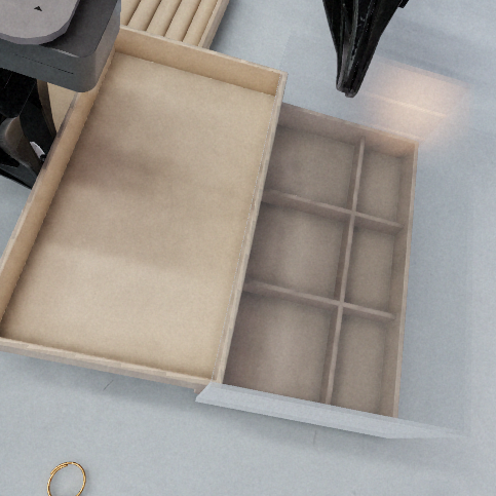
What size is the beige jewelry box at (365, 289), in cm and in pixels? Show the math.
Real size ≈ 23.9 cm
Edge pixels: (331, 427), (420, 68)
Size in pixels = √((420 - 331)² + (427 - 68)²) = 370 px
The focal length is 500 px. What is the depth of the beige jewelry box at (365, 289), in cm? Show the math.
Depth = focal length · real size / size in pixels = 500 · 23.9 / 370 = 32.3 cm
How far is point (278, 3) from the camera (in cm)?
48.5
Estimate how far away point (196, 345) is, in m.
0.300
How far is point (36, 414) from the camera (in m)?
0.308
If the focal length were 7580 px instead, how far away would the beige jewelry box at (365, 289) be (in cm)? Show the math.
Depth = focal length · real size / size in pixels = 7580 · 23.9 / 370 = 489.6 cm
